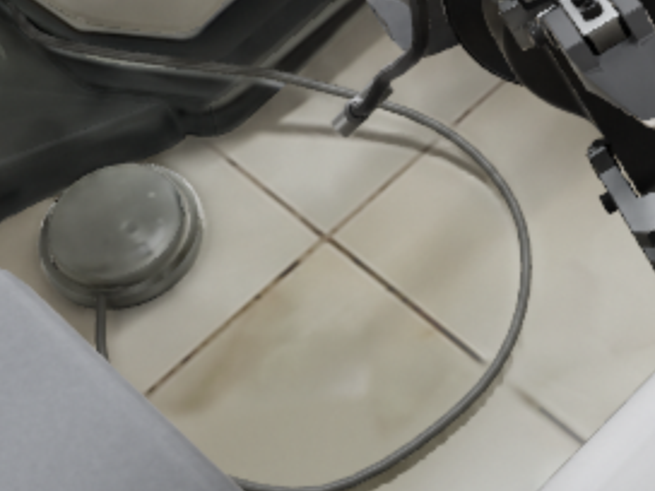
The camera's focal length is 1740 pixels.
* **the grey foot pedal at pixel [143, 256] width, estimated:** 0.15 m
